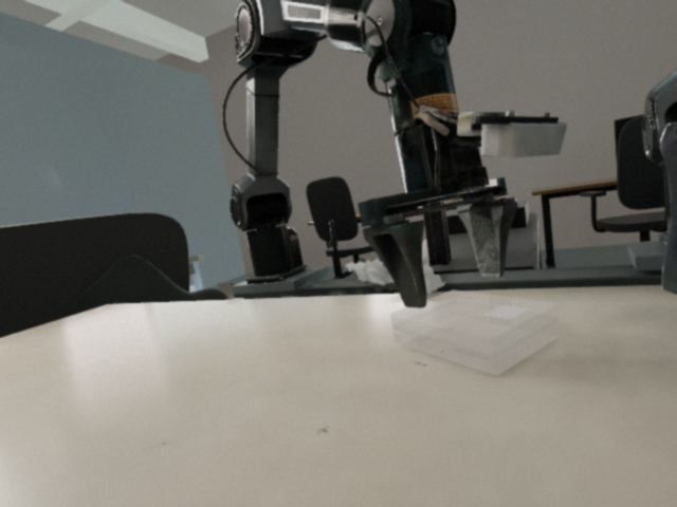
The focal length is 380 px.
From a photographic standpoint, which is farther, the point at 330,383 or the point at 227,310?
the point at 227,310

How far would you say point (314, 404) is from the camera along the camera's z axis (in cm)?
27.2

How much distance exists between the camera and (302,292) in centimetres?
62.3

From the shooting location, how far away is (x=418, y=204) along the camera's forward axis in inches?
12.30

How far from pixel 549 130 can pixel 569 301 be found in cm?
21.3

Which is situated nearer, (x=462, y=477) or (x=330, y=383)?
(x=462, y=477)

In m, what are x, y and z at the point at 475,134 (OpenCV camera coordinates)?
(0.103, -0.090, 0.285)

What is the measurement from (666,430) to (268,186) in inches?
22.47

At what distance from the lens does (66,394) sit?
0.36 m

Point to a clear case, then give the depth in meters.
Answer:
[439,329], 0.303 meters

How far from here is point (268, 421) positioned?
258 millimetres

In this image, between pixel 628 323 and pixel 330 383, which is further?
pixel 628 323

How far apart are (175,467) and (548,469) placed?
0.20 metres

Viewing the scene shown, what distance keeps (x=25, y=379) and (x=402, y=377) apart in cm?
42.2

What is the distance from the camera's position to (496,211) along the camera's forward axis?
1.128 feet

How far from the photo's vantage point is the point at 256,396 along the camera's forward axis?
296 mm

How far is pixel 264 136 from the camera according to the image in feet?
1.96

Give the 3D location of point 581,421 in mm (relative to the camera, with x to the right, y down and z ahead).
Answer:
(134, 93, 208)
